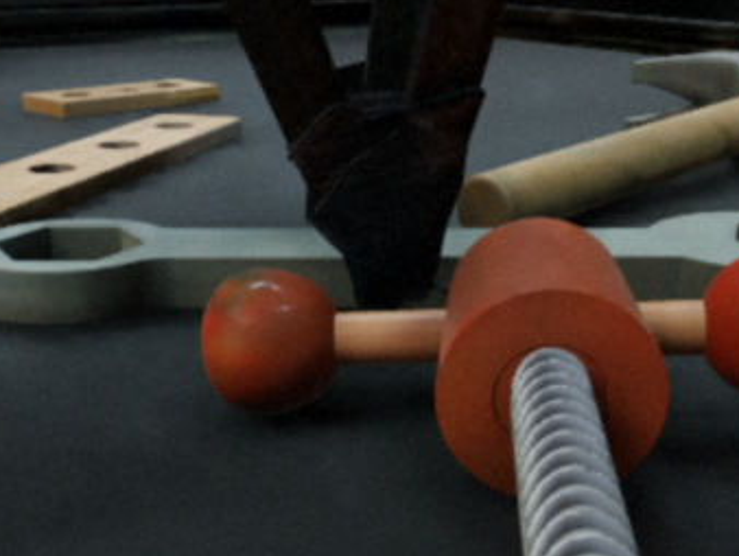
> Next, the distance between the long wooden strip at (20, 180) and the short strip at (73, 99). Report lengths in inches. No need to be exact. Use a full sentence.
Measured in 3D, the distance from the long wooden strip at (20, 180) to the short strip at (73, 99) is 5 in.
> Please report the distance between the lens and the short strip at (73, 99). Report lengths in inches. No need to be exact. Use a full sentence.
From the lens, the short strip at (73, 99) is about 16 in away.
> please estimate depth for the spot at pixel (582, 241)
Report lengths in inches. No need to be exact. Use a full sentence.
The camera is separated from the spot at pixel (582, 241) by 6 in.
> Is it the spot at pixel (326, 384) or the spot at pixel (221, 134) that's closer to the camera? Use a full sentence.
Of the spot at pixel (326, 384) and the spot at pixel (221, 134), the shallower in depth is the spot at pixel (326, 384).
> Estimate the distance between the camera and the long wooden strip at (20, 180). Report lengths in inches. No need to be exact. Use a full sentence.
The distance between the lens and the long wooden strip at (20, 180) is 11 in.
